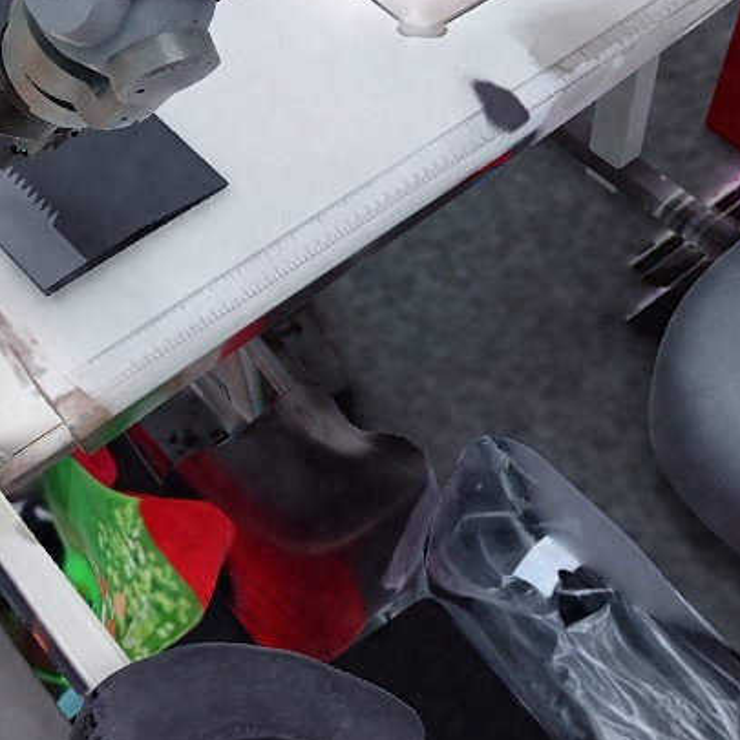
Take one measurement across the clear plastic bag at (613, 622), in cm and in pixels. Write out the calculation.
True size ≈ 15.9 cm
Opposite edges: (528, 699), (664, 577)
Size in the image = √((664 - 528)² + (699 - 577)²) = 183 px
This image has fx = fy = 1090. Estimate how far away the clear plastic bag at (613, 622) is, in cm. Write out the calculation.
Depth = focal length · true size / size in the image = 1090 · 15.9 / 183 = 94.7 cm
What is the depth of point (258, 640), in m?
1.111
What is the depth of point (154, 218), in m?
0.817
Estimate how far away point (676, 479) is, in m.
1.416
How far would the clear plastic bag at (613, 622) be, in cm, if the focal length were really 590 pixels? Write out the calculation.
Depth = focal length · true size / size in the image = 590 · 15.9 / 183 = 51.3 cm
